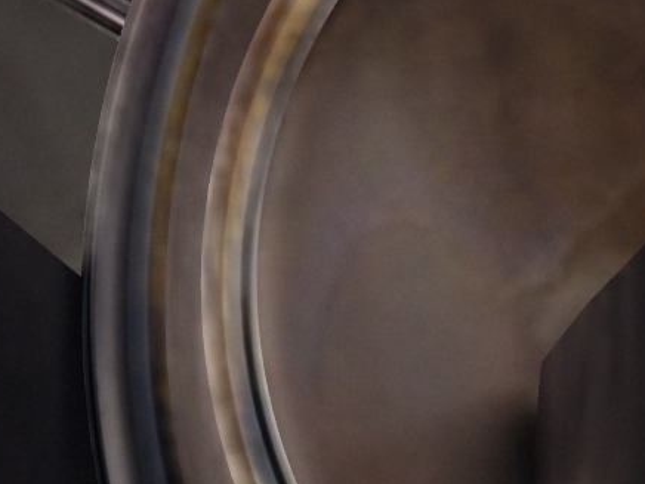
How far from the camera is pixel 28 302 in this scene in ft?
0.164

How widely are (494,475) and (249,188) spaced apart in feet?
0.095

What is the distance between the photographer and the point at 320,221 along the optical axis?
0.273ft

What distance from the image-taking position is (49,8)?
9.9 centimetres

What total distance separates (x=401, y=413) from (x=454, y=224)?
0.015m

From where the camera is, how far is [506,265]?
0.085 m

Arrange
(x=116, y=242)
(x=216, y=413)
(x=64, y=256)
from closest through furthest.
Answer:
(x=116, y=242)
(x=216, y=413)
(x=64, y=256)

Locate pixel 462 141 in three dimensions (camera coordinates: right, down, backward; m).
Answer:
(0.011, -0.008, -0.084)

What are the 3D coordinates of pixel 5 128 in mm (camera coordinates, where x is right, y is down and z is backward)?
(-29, -10, -100)

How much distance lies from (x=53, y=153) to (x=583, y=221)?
0.052 metres

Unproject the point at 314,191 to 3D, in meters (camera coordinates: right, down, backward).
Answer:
(-0.001, -0.004, -0.083)

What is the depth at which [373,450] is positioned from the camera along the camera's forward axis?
0.083 meters

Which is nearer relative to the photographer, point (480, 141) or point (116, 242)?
point (116, 242)

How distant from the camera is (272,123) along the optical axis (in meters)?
0.083

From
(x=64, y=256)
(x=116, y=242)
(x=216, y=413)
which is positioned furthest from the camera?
(x=64, y=256)

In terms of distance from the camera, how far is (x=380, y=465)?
8.3 centimetres

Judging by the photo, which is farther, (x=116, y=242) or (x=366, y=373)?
(x=366, y=373)

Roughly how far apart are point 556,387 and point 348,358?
18mm

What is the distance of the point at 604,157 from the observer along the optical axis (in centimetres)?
8.6

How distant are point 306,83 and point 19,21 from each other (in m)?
0.029

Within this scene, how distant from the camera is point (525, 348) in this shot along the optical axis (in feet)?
0.278

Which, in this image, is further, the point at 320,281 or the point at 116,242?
the point at 320,281
